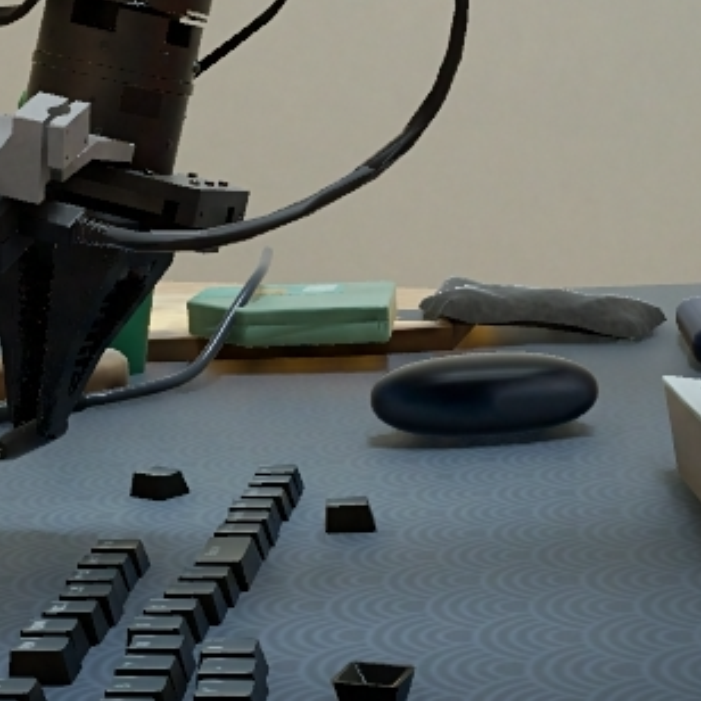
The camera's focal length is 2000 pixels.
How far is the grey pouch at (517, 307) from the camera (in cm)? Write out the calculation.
True size ≈ 12.8 cm
Endpoints: (428, 297), (659, 325)
Apparent size = √((659 - 428)² + (325 - 297)²) = 233 px
Distance = focal length × true size / apparent size = 2000 × 12.8 / 233 = 109.9 cm
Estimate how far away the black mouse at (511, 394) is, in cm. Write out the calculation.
True size ≈ 9.6 cm
Endpoints: (370, 394), (598, 394)
Apparent size = 598 - 370 = 228 px
Distance = focal length × true size / apparent size = 2000 × 9.6 / 228 = 84.2 cm
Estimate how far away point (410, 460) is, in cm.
81.7
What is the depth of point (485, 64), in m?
2.277
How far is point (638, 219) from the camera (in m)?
2.260
